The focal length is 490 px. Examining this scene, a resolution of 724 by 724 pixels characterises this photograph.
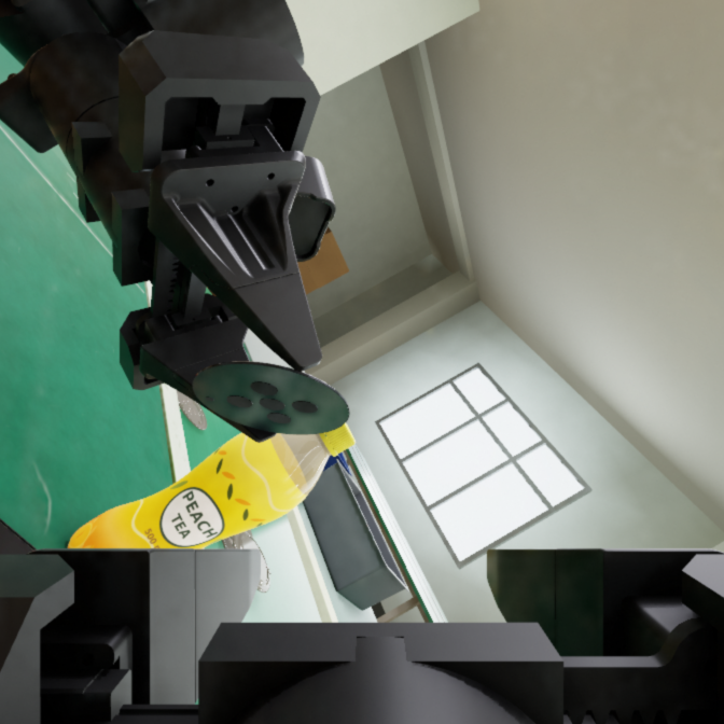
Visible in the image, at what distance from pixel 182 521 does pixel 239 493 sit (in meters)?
0.047

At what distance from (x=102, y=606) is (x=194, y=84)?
13.9cm

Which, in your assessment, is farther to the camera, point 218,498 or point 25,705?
point 218,498

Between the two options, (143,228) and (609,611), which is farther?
(143,228)

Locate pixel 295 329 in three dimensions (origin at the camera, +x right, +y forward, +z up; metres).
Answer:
(-0.024, 0.180, 0.012)

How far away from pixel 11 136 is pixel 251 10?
64.9 centimetres

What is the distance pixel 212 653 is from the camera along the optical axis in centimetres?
6.6

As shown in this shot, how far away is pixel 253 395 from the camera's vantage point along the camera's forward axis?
19.9cm

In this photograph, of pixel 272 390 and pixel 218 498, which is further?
pixel 218 498

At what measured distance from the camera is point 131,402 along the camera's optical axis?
59.7 centimetres

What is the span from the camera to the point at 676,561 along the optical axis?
9.9cm

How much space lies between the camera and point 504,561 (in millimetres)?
148

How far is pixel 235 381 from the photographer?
0.190 m

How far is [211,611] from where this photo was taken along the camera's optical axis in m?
0.128

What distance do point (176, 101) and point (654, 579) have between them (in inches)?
7.54

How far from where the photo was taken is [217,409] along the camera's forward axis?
21.6 centimetres

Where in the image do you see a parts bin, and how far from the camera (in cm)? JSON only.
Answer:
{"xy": [340, 517], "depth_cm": 110.8}

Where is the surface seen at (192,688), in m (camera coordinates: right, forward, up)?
(-0.041, 0.117, -0.078)
